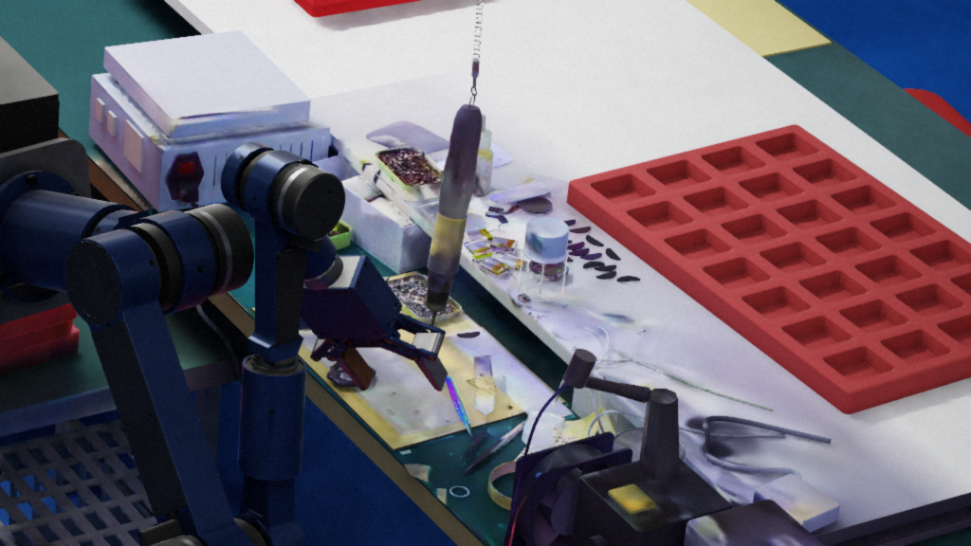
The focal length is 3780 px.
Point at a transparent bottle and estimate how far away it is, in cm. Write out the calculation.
Position in the image: (540, 284)
Opposite edges: (519, 272), (565, 277)
Size in the image = √((565 - 519)² + (277 - 272)²) = 46 px
Real size ≈ 5.2 cm
Distance from the camera = focal length · real size / size in the image = 3780 · 5.2 / 46 = 427.3 cm
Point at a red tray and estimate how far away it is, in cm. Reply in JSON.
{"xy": [891, 335], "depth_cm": 426.9}
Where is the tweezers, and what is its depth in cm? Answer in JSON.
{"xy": [485, 456], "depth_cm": 416.3}
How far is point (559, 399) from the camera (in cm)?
428.4
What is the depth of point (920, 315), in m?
4.314
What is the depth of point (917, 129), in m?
4.964
